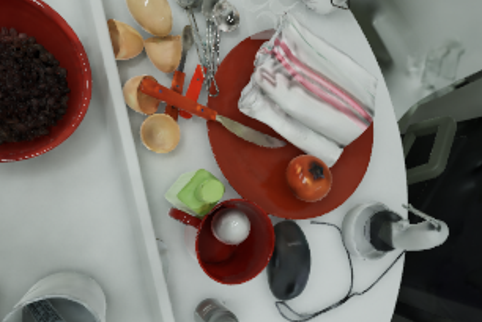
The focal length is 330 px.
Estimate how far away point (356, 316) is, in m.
0.511
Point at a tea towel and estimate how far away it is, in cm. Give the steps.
Location: (252, 103)
Edge pixels: (242, 88), (332, 163)
Span in the image = sqrt((332 - 242)^2 + (163 - 88)^2) = 117 px
True span ≈ 16.0 cm
Distance from the camera = focal length * true span / span in the image = 330 * 16.0 / 117 = 45.1 cm
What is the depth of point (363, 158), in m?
0.495
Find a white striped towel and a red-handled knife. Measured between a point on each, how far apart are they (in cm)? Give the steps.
White striped towel: at (322, 95), depth ≈ 39.7 cm
Red-handled knife: at (170, 98), depth ≈ 37.2 cm
Offset in the image plane ≈ 17.5 cm
Depth offset = 39.7 - 37.2 = 2.5 cm
Straight-line distance = sqrt(offset in the image plane^2 + depth offset^2) = sqrt(17.5^2 + 2.5^2) = 17.7 cm
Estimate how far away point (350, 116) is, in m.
0.421
